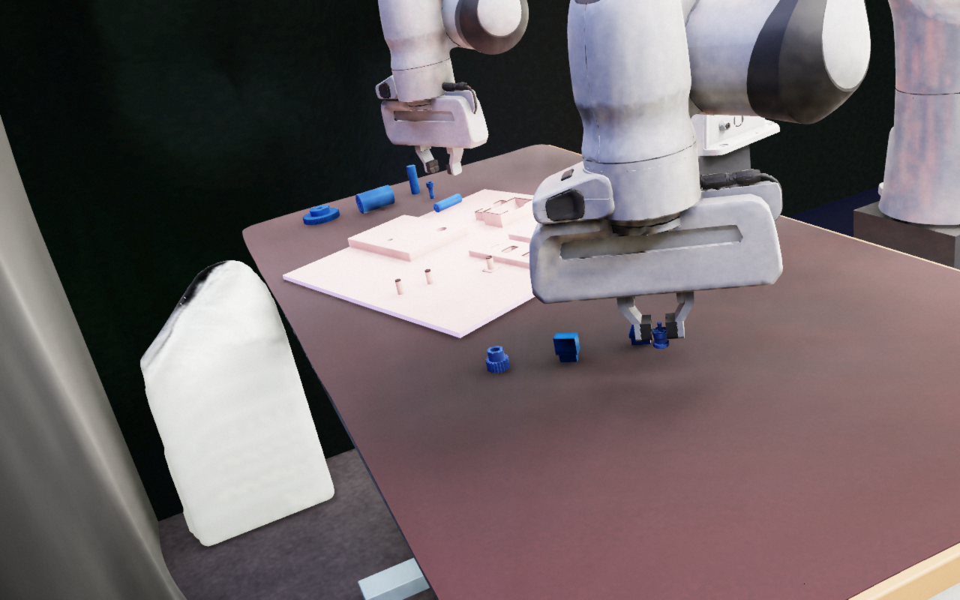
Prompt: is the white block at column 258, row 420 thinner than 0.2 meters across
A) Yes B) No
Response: B

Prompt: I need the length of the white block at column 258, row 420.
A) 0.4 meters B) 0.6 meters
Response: B

